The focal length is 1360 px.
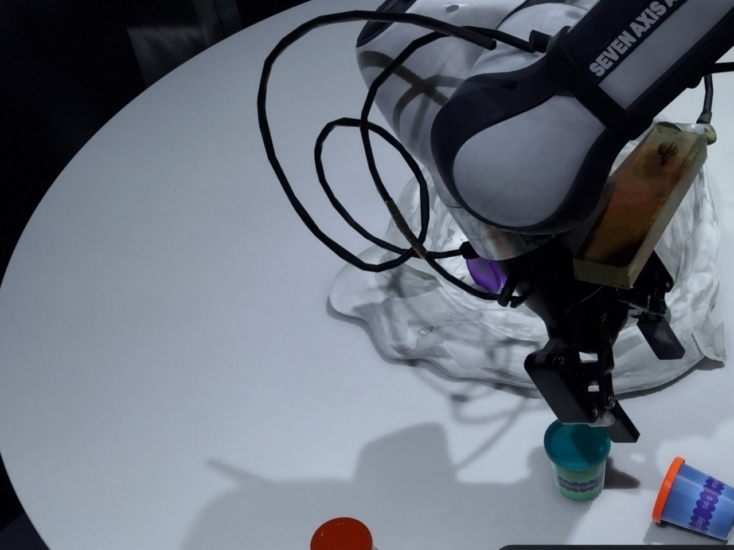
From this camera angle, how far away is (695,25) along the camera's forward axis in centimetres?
64.9

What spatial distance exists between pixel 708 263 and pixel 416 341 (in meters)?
0.260

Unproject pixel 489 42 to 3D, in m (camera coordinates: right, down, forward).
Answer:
(0.060, -0.114, 0.667)

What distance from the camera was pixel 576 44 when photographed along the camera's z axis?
67.6 centimetres

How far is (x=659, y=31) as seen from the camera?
0.656 m

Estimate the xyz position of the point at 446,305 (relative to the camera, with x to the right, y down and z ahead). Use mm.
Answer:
(69, 26, 1174)

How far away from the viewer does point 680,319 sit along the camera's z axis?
3.744 ft

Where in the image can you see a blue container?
(715, 503)

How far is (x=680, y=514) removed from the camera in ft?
3.295

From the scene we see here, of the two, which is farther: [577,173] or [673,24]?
[577,173]

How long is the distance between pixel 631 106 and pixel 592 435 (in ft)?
1.375

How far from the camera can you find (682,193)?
0.860 metres

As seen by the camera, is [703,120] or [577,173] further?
[703,120]

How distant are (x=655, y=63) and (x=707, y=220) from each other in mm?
539

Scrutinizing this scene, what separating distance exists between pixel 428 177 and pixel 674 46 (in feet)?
1.983

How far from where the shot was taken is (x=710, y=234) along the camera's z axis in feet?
3.853

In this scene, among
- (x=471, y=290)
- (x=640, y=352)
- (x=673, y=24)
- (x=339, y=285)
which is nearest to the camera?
(x=673, y=24)

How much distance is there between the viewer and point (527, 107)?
27.58 inches
